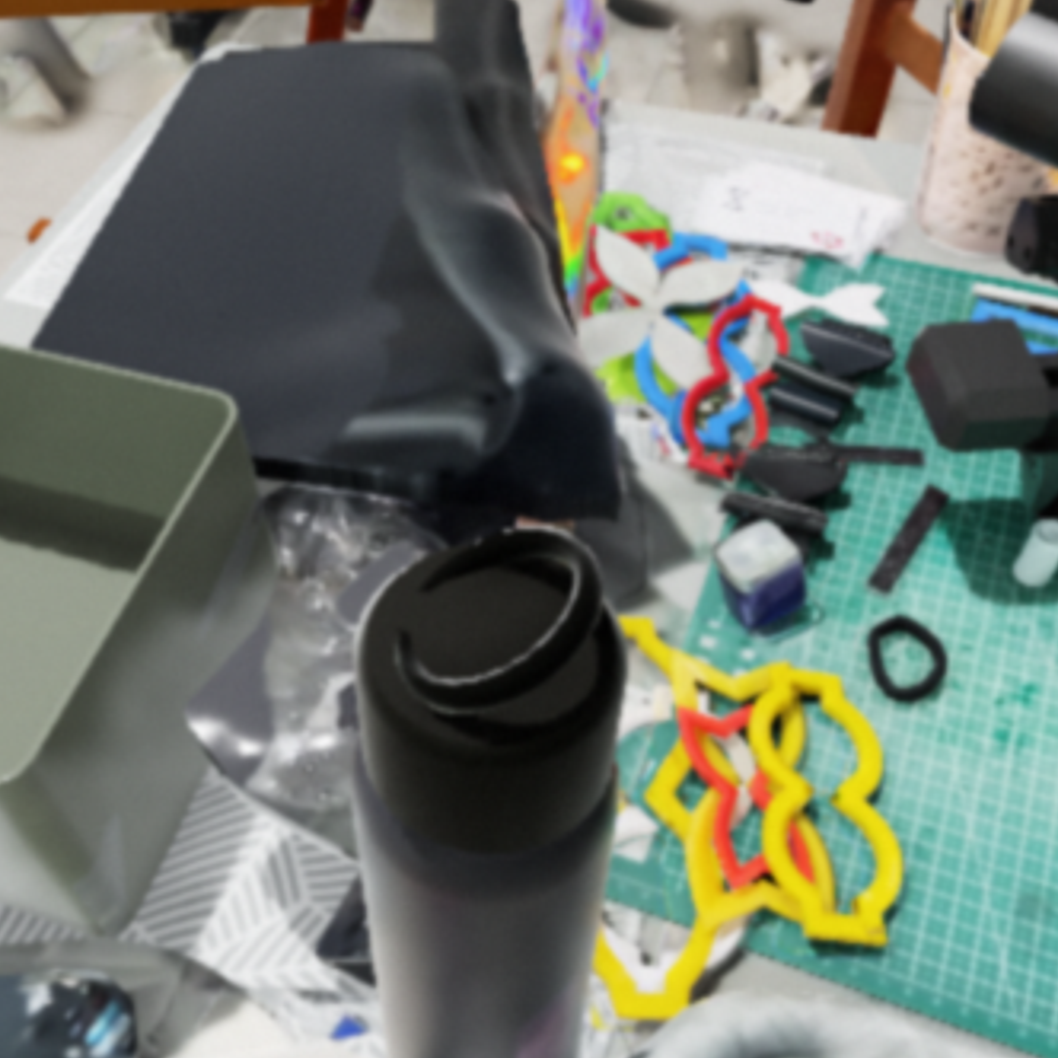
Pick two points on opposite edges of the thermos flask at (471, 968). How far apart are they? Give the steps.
True size ≈ 5.8 cm
Edges: (373, 959), (588, 980)
Size in pixels = √((588 - 373)² + (980 - 959)²) = 216 px
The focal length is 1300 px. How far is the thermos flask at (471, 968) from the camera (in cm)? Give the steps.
Depth = focal length · true size / size in pixels = 1300 · 5.8 / 216 = 34.9 cm
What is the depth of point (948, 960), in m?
0.499
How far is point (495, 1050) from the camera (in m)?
0.353
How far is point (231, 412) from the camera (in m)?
0.538
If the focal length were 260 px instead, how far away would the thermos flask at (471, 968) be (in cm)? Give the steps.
Depth = focal length · true size / size in pixels = 260 · 5.8 / 216 = 7.0 cm
